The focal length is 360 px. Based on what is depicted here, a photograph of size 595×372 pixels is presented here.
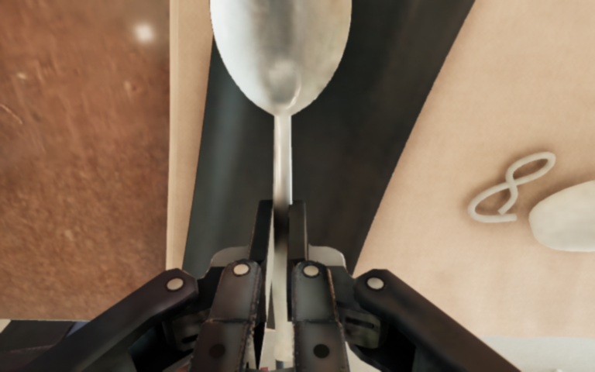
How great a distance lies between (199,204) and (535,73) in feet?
0.627

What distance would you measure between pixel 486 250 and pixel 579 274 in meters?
0.073

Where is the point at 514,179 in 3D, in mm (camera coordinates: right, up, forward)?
(129, 4, 217)

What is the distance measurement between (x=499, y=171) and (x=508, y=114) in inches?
1.39

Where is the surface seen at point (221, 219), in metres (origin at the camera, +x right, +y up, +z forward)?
(-0.045, -0.020, 0.217)

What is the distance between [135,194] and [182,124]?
0.208ft

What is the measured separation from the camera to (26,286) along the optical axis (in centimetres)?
27.0

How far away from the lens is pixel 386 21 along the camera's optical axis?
0.164 metres

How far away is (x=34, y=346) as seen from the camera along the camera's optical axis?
0.419 metres

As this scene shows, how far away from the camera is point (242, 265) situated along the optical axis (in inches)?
4.33

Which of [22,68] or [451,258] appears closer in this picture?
[22,68]

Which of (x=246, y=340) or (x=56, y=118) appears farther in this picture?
(x=56, y=118)

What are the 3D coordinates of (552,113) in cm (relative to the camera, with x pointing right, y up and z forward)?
(13.8, 3.9, 19.7)

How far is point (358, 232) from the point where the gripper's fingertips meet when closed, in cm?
7.5

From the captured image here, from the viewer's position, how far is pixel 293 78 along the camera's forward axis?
12.9 cm

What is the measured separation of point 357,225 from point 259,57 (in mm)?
122

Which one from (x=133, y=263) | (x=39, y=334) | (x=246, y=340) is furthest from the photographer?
(x=39, y=334)

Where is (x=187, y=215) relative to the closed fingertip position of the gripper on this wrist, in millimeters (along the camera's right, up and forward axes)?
(-63, -4, 76)

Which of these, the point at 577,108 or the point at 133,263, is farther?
the point at 133,263

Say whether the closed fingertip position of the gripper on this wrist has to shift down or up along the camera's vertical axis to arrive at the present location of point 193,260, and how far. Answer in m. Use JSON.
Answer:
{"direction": "down", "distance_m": 0.030}

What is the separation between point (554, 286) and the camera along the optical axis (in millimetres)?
259

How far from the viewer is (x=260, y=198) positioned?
0.709 feet

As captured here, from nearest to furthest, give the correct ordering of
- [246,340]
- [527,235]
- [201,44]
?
[246,340] → [201,44] → [527,235]

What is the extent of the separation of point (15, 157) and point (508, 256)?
0.319 metres

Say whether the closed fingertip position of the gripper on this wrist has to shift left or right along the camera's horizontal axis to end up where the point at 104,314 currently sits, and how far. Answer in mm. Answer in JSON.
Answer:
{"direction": "left", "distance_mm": 44}

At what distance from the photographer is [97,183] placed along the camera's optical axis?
22.7cm

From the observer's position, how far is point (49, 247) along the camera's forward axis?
9.93 inches
